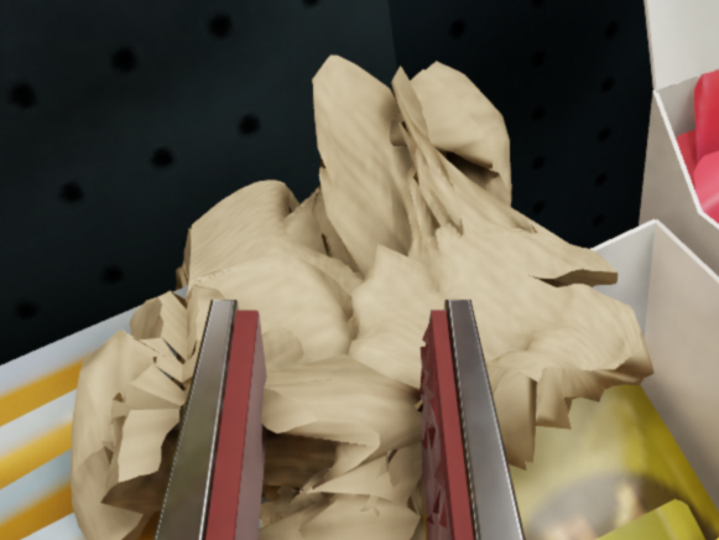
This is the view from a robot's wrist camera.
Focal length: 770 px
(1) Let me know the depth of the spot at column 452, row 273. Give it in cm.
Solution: ~15.0 centimeters
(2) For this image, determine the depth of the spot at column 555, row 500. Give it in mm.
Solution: ~192 millimeters
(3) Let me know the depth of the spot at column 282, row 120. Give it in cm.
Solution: ~21.4 centimeters
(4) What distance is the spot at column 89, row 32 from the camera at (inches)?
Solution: ~7.0 inches
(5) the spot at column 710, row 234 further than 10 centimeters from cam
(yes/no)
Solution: Yes
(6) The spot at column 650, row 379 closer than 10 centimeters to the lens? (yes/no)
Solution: No
